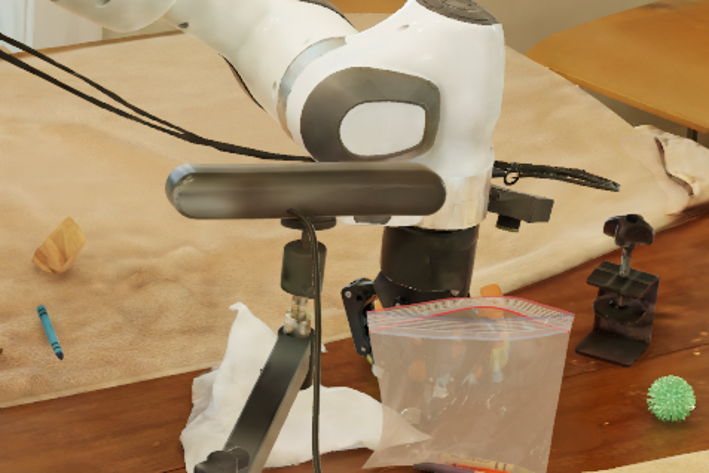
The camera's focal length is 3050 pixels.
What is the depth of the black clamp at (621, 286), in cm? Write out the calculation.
Actual span ≈ 13.2 cm
Edge pixels: (610, 362), (633, 214)
Span in the image = √((633 - 610)² + (362 - 214)²) = 150 px
Distance from the camera = focal length × actual span / span in the image = 3050 × 13.2 / 150 = 268.4 cm
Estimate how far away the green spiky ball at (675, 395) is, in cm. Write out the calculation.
Actual span ≈ 4.0 cm
Edge pixels: (651, 413), (690, 386)
Span in the image = √((690 - 651)² + (413 - 386)²) = 47 px
Distance from the camera = focal length × actual span / span in the image = 3050 × 4.0 / 47 = 259.6 cm
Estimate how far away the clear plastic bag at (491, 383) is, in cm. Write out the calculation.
Actual span ≈ 14.3 cm
Edge pixels: (377, 380), (560, 386)
Span in the image = √((560 - 377)² + (386 - 380)²) = 183 px
Distance from the camera = focal length × actual span / span in the image = 3050 × 14.3 / 183 = 238.3 cm
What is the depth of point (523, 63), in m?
3.20
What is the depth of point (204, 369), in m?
2.53
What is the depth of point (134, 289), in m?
2.64
